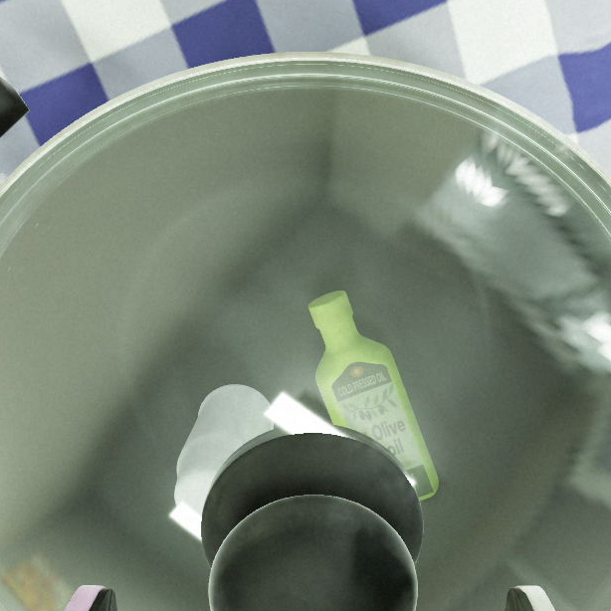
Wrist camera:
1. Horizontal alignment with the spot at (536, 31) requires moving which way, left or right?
right
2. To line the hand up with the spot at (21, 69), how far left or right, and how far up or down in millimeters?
left: 145, up: 160
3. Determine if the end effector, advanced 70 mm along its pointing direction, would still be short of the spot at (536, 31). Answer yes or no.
yes
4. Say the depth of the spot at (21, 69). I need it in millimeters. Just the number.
207
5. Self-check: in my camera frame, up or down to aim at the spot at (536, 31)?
up
